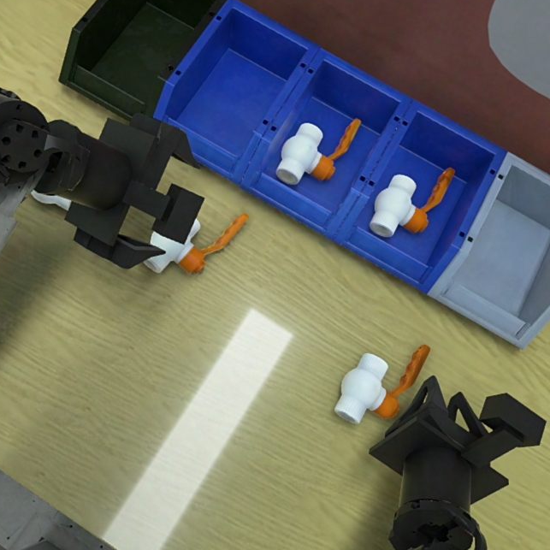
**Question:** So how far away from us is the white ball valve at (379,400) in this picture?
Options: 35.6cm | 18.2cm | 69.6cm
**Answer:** 69.6cm

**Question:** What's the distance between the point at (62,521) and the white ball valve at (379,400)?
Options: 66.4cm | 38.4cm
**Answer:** 66.4cm

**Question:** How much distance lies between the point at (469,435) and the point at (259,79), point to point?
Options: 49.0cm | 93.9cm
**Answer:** 49.0cm

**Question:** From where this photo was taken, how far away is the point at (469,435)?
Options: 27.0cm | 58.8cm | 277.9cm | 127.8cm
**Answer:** 58.8cm

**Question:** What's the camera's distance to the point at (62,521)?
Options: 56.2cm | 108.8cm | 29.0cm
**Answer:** 108.8cm

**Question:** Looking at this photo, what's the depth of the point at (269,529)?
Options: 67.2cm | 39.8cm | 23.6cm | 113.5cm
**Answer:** 67.2cm

